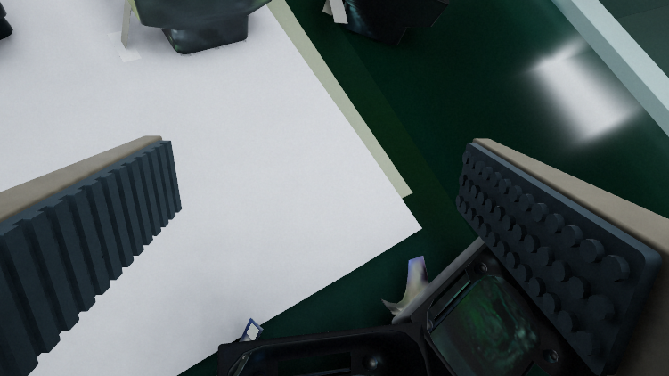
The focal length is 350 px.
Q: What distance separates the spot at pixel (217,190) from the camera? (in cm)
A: Roughly 20.4 cm.
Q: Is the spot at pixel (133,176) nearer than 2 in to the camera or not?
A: Nope.
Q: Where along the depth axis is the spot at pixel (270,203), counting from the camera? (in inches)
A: Roughly 8.3 in.
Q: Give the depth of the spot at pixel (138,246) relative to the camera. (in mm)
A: Roughly 72 mm.
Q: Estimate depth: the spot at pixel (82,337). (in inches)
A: Roughly 6.2 in.
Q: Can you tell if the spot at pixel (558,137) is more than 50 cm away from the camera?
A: Nope.
